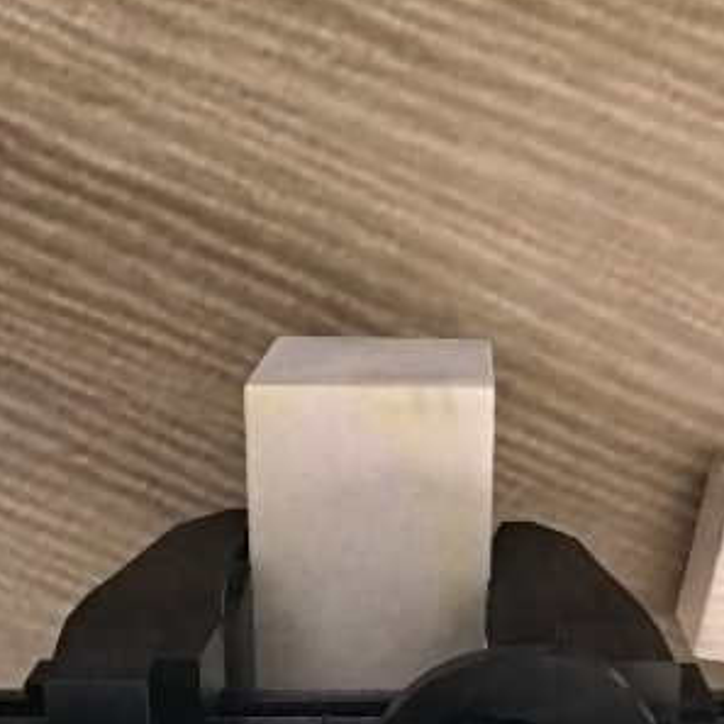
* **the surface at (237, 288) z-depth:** 212 millimetres.
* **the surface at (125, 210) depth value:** 210 millimetres.
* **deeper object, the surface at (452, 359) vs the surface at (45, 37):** The surface at (45, 37).
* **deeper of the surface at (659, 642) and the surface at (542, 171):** The surface at (542, 171).
